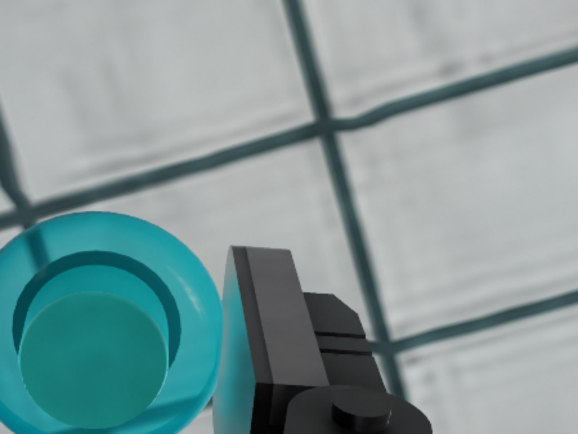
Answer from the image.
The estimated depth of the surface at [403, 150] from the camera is 8.2 inches.
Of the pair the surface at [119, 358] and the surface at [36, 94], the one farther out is the surface at [36, 94].
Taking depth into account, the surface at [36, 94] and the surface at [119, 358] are 2.5 inches apart.
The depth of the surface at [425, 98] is 8.1 inches.
